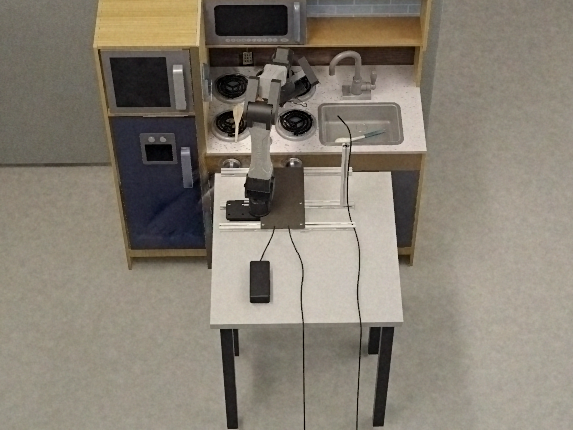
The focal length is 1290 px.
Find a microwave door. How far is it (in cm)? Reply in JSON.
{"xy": [262, 13], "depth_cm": 388.8}
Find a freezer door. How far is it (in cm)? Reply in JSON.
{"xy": [128, 84], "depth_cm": 377.2}
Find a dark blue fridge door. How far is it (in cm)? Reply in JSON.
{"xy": [161, 162], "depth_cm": 403.4}
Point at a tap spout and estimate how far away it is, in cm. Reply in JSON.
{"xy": [348, 54], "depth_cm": 401.6}
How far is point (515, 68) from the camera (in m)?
5.139
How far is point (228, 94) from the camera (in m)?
4.153
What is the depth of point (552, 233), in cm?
459.8
